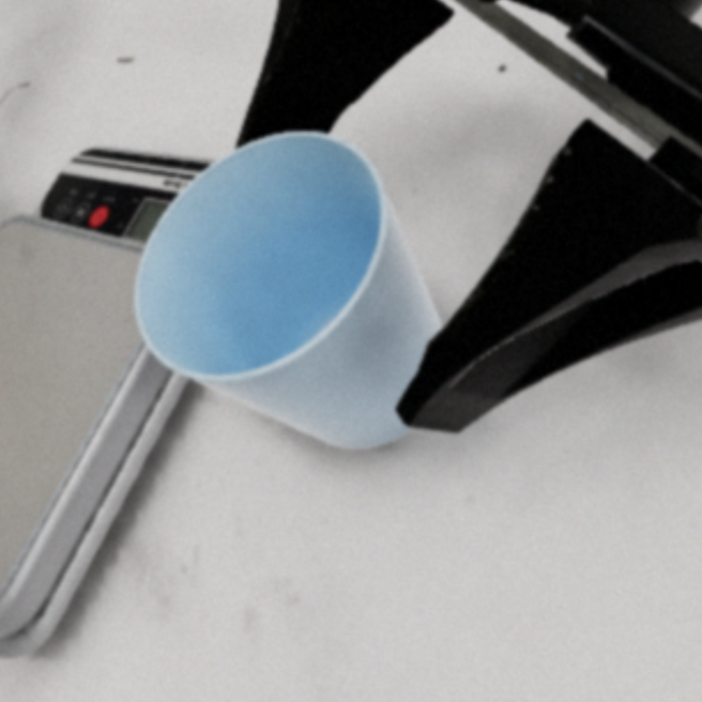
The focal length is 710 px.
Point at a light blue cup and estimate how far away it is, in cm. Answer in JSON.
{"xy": [339, 325], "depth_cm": 16.0}
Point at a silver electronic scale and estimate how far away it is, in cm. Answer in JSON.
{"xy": [56, 334], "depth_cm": 28.0}
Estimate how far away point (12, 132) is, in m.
0.46
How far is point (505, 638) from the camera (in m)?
0.19
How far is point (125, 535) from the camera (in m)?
0.26
